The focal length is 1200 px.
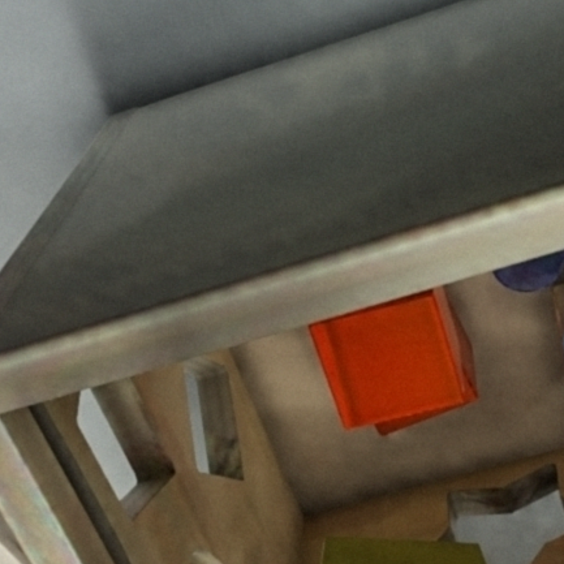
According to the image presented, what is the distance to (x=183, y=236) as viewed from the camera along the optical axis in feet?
0.71

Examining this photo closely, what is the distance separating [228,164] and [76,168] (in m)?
0.06

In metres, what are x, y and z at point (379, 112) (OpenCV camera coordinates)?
(0.020, -0.034, 0.242)

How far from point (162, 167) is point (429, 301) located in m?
0.07

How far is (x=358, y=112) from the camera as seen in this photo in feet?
0.81

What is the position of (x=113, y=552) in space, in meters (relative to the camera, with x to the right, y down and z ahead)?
(-0.032, 0.052, 0.232)

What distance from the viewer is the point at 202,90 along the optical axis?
12.38 inches

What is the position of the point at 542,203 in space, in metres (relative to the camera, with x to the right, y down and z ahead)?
(0.039, -0.012, 0.177)

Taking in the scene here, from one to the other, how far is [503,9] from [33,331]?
0.466ft

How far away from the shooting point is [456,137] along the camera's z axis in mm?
212

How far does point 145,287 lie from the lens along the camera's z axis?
20.1 cm

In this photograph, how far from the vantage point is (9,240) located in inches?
13.58

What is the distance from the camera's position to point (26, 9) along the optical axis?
31.6 centimetres

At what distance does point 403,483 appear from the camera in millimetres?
351

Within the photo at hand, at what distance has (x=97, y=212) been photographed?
9.81 inches

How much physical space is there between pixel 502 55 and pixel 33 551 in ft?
0.44
